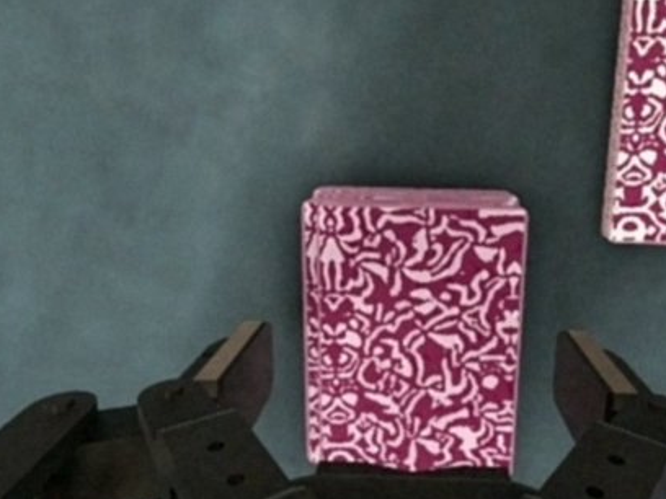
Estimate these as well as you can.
point <392, 309> forward offset from fingertips along the approach axis ... 0.01 m
finger alignment to point <392, 309> ... 0.01 m left; 0.01 m up
